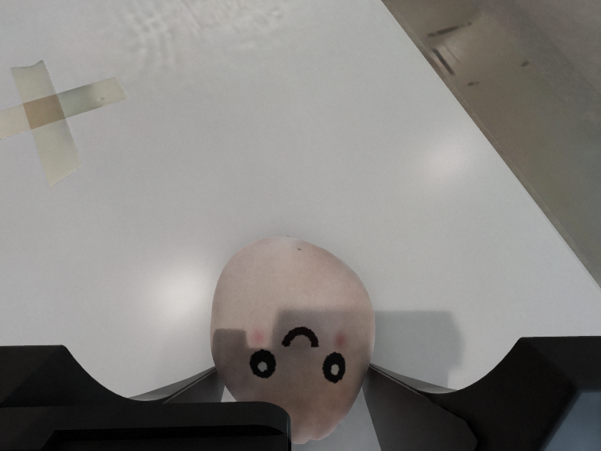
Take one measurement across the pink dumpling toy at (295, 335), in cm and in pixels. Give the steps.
Actual size ≈ 8.3 cm
Opposite edges: (219, 278), (362, 385)
Apparent size = sqrt((362 - 219)^2 + (385 - 278)^2) = 179 px
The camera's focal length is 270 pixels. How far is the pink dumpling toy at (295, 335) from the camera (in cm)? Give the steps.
Distance = focal length * actual size / apparent size = 270 * 8.3 / 179 = 12.5 cm
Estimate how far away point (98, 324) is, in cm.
17.1
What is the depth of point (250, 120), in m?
0.224
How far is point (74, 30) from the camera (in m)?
0.235
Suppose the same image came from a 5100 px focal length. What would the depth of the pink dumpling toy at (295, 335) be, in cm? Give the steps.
Distance = focal length * actual size / apparent size = 5100 * 8.3 / 179 = 236.5 cm
